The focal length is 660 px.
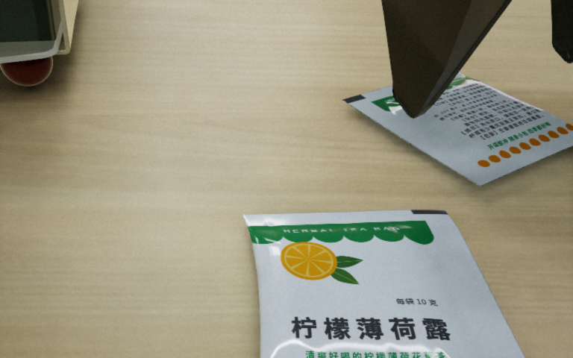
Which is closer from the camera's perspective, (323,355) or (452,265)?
(323,355)

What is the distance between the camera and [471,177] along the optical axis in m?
0.237

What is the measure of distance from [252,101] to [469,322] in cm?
15.2

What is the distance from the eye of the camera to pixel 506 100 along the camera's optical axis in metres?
0.281

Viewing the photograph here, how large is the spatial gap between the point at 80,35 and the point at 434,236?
0.236 m

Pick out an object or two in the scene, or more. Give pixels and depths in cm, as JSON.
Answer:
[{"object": "sachet", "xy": [476, 147], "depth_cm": 25.2}]

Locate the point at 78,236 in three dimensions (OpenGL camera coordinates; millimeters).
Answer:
(-65, -18, -207)

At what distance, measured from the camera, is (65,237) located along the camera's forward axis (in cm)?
20.6

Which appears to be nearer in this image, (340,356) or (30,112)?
(340,356)

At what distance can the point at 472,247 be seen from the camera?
0.210 metres

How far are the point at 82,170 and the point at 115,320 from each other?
80mm

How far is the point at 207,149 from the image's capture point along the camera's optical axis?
256mm

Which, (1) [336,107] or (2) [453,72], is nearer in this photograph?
(2) [453,72]

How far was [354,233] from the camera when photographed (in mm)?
204

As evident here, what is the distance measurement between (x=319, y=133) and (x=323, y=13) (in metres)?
0.156

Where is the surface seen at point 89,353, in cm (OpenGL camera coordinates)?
(-5.0, -4.4, -16.7)

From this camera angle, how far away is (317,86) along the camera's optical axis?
0.310m

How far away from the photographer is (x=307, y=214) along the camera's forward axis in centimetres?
21.5
